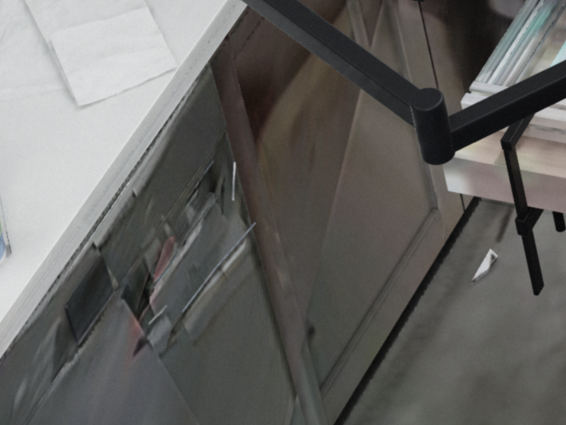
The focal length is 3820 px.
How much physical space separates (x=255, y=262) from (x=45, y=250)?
0.506 m

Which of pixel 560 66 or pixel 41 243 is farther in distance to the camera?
pixel 41 243

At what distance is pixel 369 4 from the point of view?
190.29 inches

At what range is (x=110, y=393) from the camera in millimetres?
4359

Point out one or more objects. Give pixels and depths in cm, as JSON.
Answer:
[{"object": "white paper napkin", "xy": [83, 60], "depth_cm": 437.6}]

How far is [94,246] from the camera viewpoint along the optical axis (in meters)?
4.260

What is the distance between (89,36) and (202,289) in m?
0.338

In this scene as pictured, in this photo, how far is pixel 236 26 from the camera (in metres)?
4.506

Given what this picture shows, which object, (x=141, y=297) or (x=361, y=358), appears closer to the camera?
(x=141, y=297)

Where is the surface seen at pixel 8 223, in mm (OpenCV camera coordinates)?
(-303, 12, 4215)

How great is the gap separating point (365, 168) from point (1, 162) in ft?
2.456

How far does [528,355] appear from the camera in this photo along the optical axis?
511.9 centimetres

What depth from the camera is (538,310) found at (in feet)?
16.986

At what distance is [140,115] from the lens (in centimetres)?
430.6

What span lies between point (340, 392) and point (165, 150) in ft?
2.250

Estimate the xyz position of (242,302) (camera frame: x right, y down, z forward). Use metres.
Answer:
(-0.049, 0.108, 4.612)

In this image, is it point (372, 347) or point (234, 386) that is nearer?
point (234, 386)

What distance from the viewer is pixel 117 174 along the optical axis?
4.270 m
